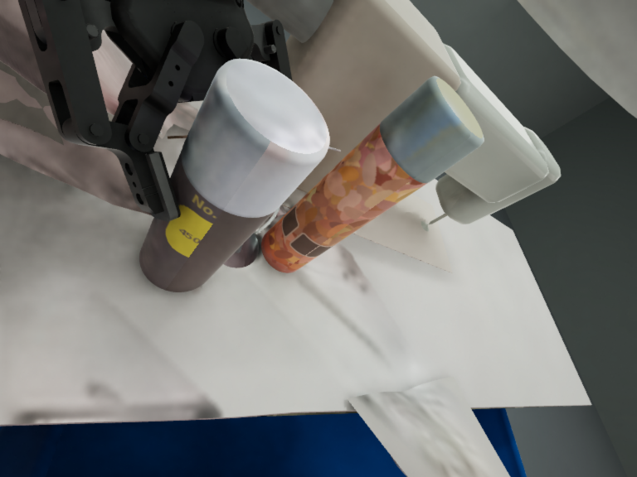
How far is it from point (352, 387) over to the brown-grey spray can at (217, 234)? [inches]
about 9.9 in
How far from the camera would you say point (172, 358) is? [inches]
about 9.3 in
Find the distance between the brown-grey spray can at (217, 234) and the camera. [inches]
about 7.1 in
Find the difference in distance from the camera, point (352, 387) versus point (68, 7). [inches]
about 8.7 in
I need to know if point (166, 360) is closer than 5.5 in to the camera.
no
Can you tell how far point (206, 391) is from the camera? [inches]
about 9.5 in
